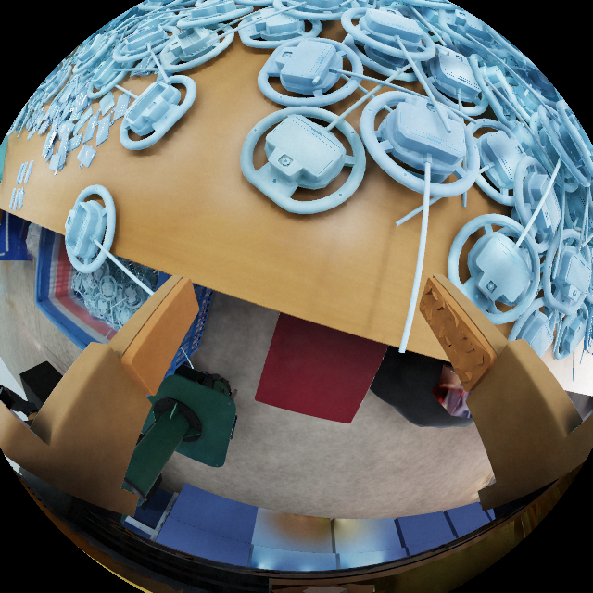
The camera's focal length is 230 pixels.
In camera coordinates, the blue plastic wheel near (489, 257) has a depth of 0.146 m.
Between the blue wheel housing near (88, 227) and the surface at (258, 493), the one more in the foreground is the blue wheel housing near (88, 227).
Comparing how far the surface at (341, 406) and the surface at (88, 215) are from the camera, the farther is the surface at (341, 406).
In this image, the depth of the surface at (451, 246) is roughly 0.176 m.
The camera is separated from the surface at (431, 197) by 0.175 m.
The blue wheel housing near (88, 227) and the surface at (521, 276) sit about 0.423 m from each other.
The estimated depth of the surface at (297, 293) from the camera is 0.193 m.
